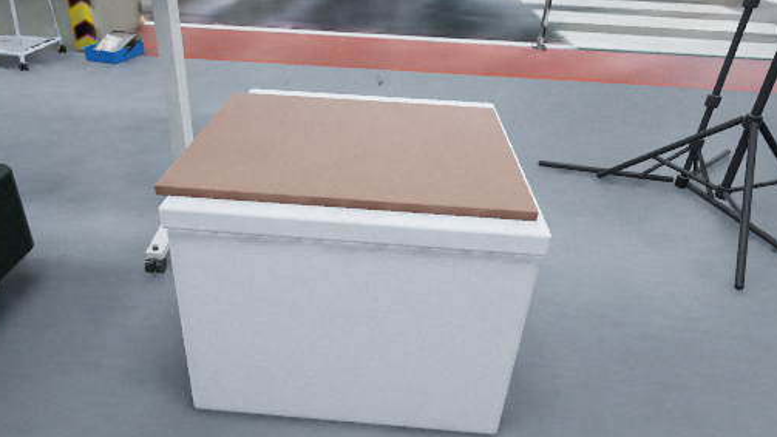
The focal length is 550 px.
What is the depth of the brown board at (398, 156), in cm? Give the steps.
Actual span ≈ 58.1 cm
Endpoints: (191, 142), (517, 164)
Apparent span = √((517 − 191)² + (164 − 142)²) = 327 px
Distance from the camera = focal length × actual span ÷ apparent span = 550 × 58.1 ÷ 327 = 97.7 cm
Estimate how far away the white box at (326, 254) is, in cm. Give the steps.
Actual span ≈ 57.1 cm
Endpoints: (168, 241), (537, 273)
Apparent span = √((537 − 168)² + (273 − 241)²) = 370 px
Distance from the camera = focal length × actual span ÷ apparent span = 550 × 57.1 ÷ 370 = 84.9 cm
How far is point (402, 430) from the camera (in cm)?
103.8
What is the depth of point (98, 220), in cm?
164.3
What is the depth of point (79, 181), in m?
1.851
